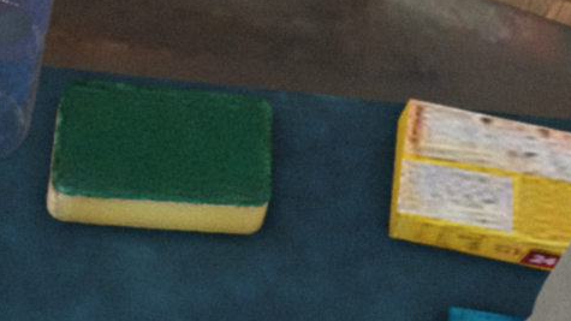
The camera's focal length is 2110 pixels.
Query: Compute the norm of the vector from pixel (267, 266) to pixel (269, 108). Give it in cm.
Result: 8.1 centimetres
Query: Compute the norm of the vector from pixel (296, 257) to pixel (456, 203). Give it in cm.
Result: 8.7 centimetres
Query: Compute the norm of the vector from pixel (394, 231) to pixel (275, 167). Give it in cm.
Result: 7.0 centimetres
